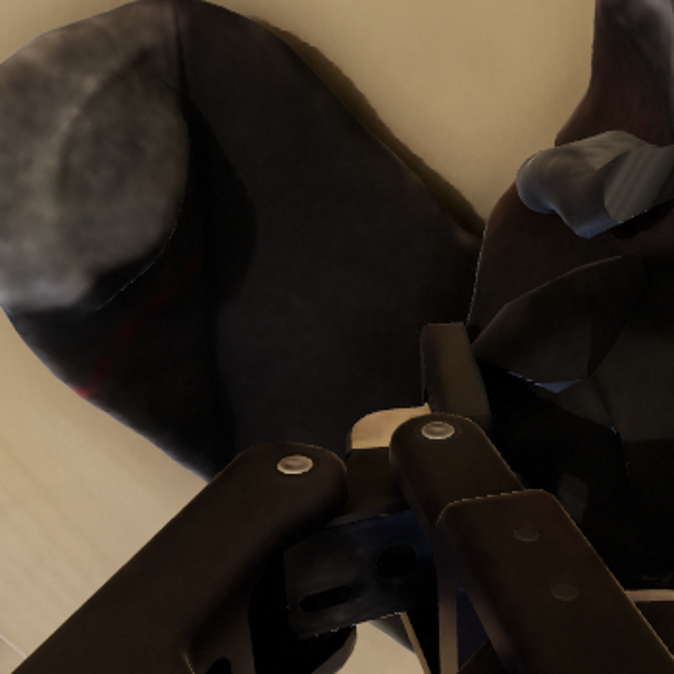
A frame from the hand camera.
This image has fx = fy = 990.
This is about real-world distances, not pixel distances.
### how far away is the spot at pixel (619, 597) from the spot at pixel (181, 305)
~111 mm

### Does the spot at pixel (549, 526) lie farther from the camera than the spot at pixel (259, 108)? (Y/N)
N

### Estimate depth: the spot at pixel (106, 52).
~163 mm

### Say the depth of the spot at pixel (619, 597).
~83 mm

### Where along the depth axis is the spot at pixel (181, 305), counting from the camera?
~177 mm

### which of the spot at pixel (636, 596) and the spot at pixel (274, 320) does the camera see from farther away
the spot at pixel (274, 320)

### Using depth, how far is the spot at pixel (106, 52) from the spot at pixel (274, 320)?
~56 mm

